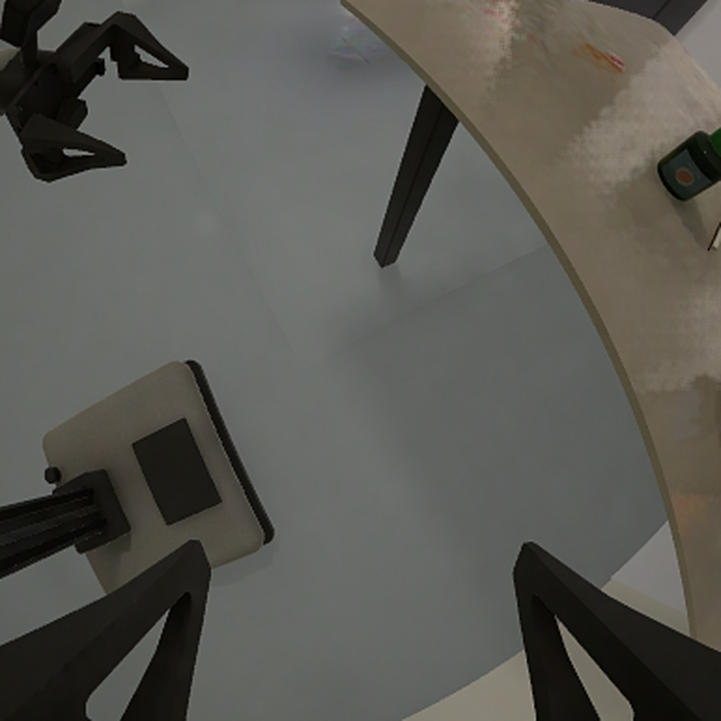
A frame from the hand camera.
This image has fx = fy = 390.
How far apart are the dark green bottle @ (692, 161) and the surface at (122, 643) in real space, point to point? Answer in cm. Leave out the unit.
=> 54.2
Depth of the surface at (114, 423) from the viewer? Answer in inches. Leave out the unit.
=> 29.6
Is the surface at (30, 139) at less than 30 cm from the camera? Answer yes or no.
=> yes
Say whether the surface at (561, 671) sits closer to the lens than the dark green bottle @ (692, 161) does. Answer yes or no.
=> yes
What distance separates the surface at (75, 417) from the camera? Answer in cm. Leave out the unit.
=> 75.1
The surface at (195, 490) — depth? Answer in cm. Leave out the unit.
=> 74.0
